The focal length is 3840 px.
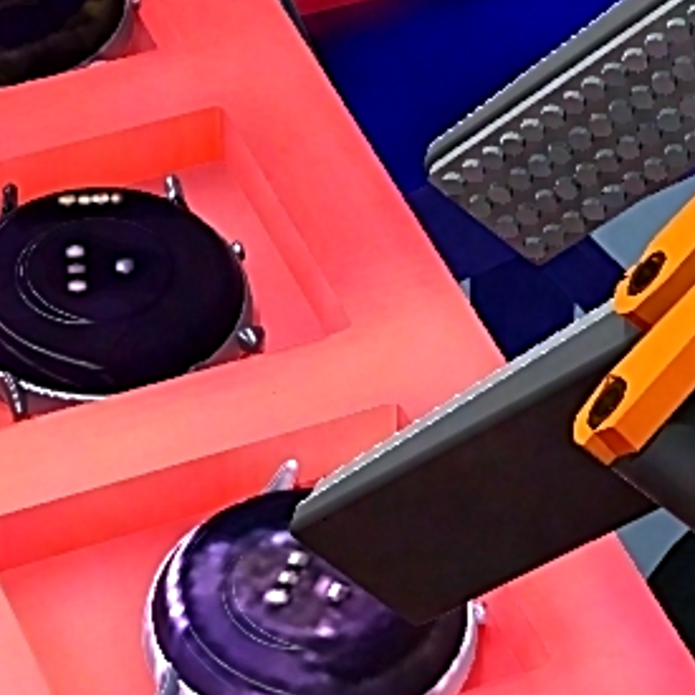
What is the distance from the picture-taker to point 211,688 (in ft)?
1.66

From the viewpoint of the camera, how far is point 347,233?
563mm

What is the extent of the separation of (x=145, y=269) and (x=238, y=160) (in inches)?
1.30

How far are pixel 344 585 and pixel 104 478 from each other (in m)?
0.04

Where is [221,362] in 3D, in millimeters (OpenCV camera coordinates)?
(-18, 2, 553)

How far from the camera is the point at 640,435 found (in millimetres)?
396

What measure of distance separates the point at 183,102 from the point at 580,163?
0.10 metres

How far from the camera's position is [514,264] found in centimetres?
151.4

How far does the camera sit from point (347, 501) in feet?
1.50

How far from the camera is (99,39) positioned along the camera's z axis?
0.60 metres

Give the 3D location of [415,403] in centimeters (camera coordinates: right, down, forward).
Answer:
(1.0, 0.8, 53.8)

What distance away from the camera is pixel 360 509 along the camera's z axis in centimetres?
45.6

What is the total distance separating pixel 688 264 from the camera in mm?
406

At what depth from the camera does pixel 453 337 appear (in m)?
0.55

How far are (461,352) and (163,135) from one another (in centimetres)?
6.6

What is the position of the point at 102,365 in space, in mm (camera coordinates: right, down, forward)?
(-35, 2, 545)
